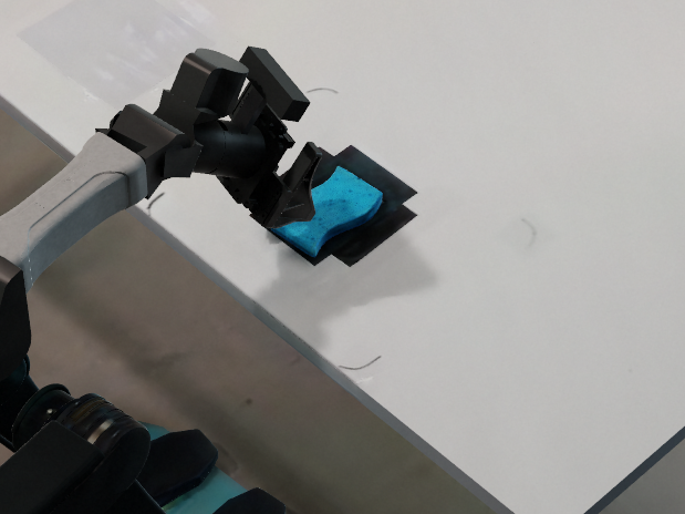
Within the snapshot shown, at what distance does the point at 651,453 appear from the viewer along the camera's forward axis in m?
2.49

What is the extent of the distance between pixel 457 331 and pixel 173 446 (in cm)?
84.0

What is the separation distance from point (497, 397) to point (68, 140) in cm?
60.0

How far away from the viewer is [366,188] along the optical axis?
270.6 centimetres

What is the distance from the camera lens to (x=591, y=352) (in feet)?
8.44

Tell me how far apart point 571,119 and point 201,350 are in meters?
0.92

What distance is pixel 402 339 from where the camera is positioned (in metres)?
2.59

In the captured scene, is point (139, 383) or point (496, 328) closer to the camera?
point (496, 328)

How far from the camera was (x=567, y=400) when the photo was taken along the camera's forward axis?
99.75 inches

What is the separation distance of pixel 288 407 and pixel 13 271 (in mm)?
1248

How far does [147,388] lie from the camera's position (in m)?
3.48

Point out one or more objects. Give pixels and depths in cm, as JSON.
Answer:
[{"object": "blue sponge", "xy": [338, 213], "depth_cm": 268.3}]

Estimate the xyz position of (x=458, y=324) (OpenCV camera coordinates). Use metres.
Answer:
(0.123, 0.071, 2.601)

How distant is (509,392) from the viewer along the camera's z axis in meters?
2.54

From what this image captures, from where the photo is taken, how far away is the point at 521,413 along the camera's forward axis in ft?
8.28

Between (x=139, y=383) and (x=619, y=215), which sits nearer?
(x=619, y=215)

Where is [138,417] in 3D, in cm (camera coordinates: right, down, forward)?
(-28.7, 22.5, 345.3)

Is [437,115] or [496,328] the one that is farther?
[437,115]
